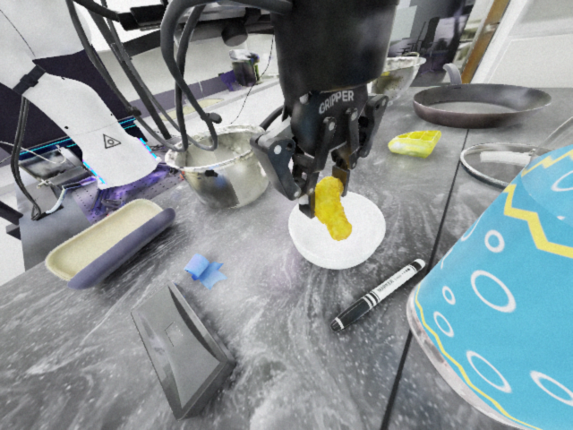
Say whether the surface at x=182, y=116 is located less than 6 cm from the camera that shot this.
Answer: no
Compare the frying pan at x=455, y=101 with the marker pen at x=376, y=295: which one is closer to the camera? Reply in plain English.
Answer: Pretty sure it's the marker pen.
Is the black eraser at x=181, y=354 nearer the camera than the surface at x=531, y=265, or is it the reverse? Reply in plain English.
Answer: The surface at x=531, y=265 is nearer the lens.
What distance separates the black eraser at x=181, y=354 from the frying pan at x=455, y=101? Reply in plain English.
Answer: That's roughly 88.2 cm.
What's the camera depth reading for the surface at x=508, y=222? Reply in plain English.
Answer: Estimated at 7.7 cm.
What's the depth of the surface at x=31, y=119 in this frame? Reply in plain English.
Answer: About 60.8 cm from the camera.
Which is nearer in depth, the surface at x=342, y=417 or the surface at x=471, y=233? Reply in plain English.
Answer: The surface at x=471, y=233 is in front.
